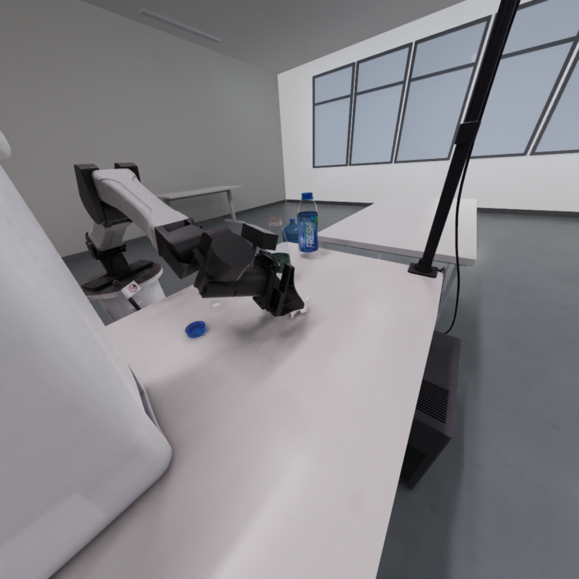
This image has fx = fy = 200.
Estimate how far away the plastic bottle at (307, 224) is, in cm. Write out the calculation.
Real span ≈ 21.2 cm
Endpoints: (307, 192), (307, 258)
Apparent span = 258 - 192 = 66 px
Depth = focal length · real span / apparent span = 200 · 21.2 / 66 = 64.2 cm
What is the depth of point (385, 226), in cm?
100.5
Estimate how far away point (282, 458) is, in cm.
23.8
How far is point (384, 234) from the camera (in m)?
0.904
